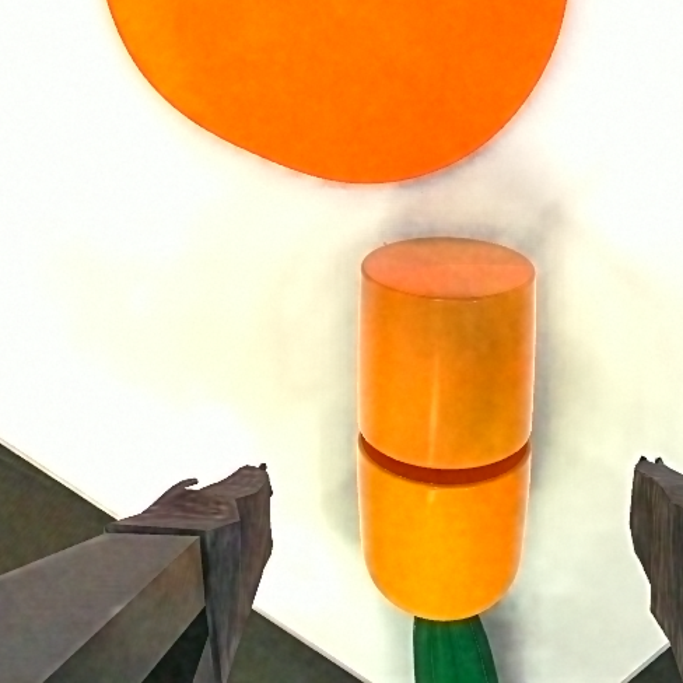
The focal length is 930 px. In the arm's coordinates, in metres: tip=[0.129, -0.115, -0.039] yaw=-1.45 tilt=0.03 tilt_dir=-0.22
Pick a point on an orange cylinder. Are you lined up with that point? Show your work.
Orange cylinder: pixel (465, 358)
Spot straight below the gripper: (443, 376)
Offset right in the picture: about 0.003 m
Offset up in the picture: about 0.004 m
Picture right, in the arm's axes = (cos(yaw), sin(yaw)) = (cos(-1.45), sin(-1.45)) = (0.121, -0.993)
Picture up, in the arm's axes = (-sin(yaw), cos(yaw)) = (0.993, 0.121)
Move = offset right * picture right + offset up * picture up = 0.003 * (0.121, -0.993) + 0.004 * (0.993, 0.121) = (0.004, -0.002) m
Goal = tip + move = (0.129, -0.115) + (0.004, -0.002) = (0.133, -0.117) m
Distance to move = sqrt(0.004^2 + (-0.002)^2) = 0.004 m
Lined up (within 0.02 m)? 0.004 < 0.02, so yes
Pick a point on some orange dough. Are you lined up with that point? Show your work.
Orange dough: pixel (389, 0)
Spot straight below the gripper: (443, 376)
Offset right in the picture: about -0.011 m
Offset up in the picture: about 0.066 m
Picture right, in the arm's axes = (cos(yaw), sin(yaw)) = (cos(-1.45), sin(-1.45)) = (0.121, -0.993)
Picture up, in the arm's axes = (-sin(yaw), cos(yaw)) = (0.993, 0.121)
Move = offset right * picture right + offset up * picture up = -0.011 * (0.121, -0.993) + 0.066 * (0.993, 0.121) = (0.064, 0.019) m
Goal = tip + move = (0.129, -0.115) + (0.064, 0.019) = (0.193, -0.096) m
Distance to move = sqrt(0.064^2 + 0.019^2) = 0.067 m
Lined up (within 0.02 m)? 0.067 >= 0.02, so no
